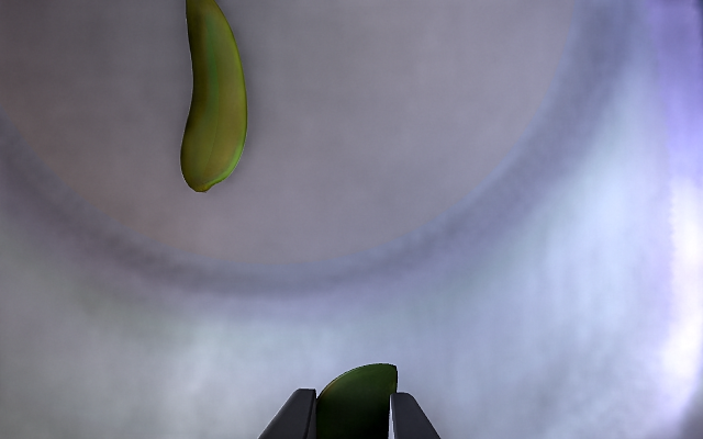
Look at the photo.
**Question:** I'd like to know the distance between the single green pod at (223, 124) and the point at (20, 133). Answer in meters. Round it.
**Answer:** 0.04

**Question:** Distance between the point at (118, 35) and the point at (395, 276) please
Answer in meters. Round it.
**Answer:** 0.08

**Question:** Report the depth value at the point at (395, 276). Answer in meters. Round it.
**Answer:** 0.19

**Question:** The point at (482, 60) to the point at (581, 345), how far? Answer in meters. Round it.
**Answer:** 0.07

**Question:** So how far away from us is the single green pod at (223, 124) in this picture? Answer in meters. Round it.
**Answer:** 0.16

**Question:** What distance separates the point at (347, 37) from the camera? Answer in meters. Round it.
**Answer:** 0.16

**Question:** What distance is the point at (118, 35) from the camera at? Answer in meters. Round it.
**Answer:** 0.15

